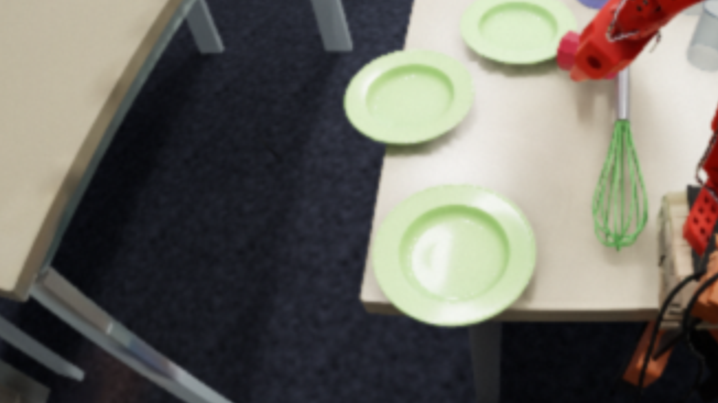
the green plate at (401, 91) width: 13 centimetres
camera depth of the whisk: 51 centimetres
